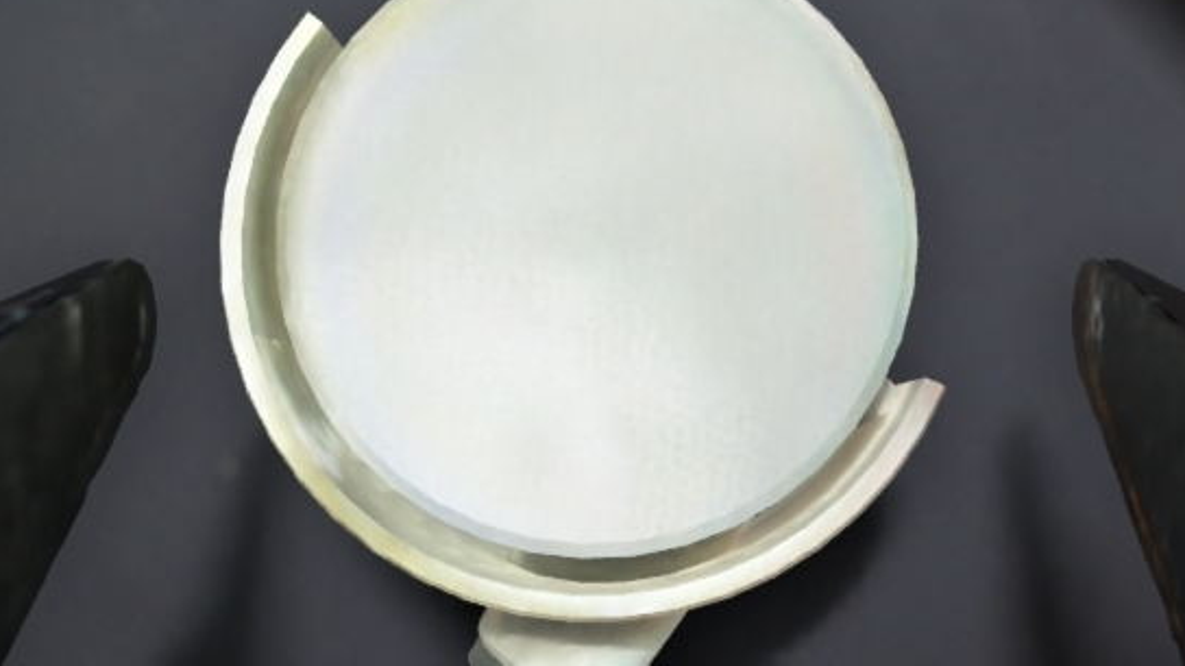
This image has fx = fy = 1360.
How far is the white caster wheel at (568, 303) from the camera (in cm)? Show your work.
True span ≈ 4.5 cm
Edges: (263, 422), (910, 172)
Span in pixels = √((910 − 263)² + (422 − 172)²) = 694 px
Depth = focal length × true span / span in pixels = 1360 × 4.5 / 694 = 8.8 cm
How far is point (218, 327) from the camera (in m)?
0.12
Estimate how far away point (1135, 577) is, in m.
0.12
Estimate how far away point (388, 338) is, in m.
0.09
